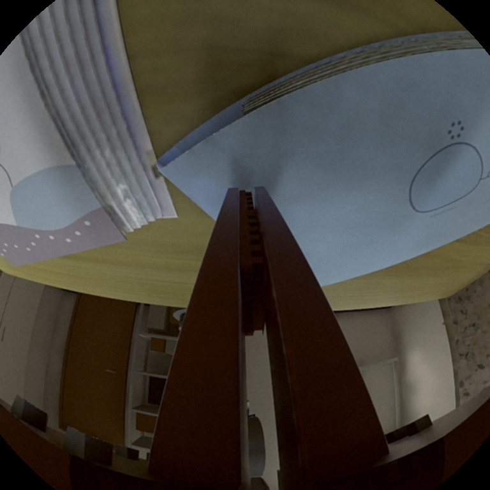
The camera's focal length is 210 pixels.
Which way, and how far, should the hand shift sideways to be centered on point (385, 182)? 60 mm to the right
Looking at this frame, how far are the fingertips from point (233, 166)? 19 mm
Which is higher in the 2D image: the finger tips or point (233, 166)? Point (233, 166)
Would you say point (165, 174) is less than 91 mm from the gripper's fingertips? Yes
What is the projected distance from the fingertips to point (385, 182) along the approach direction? 6 mm
